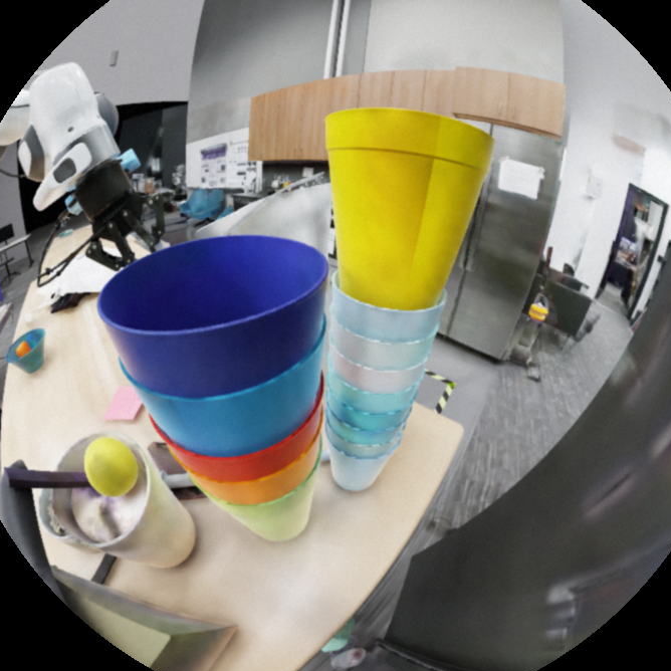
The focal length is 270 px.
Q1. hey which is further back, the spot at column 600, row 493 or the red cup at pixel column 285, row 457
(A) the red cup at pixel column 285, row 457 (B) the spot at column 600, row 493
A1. (B) the spot at column 600, row 493

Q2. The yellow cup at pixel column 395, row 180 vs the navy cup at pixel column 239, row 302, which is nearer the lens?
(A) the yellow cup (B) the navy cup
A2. (A) the yellow cup

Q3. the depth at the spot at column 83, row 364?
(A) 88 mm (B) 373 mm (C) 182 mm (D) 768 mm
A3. (B) 373 mm

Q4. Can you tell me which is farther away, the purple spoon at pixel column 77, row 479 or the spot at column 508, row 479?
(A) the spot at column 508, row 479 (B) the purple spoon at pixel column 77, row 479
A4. (A) the spot at column 508, row 479

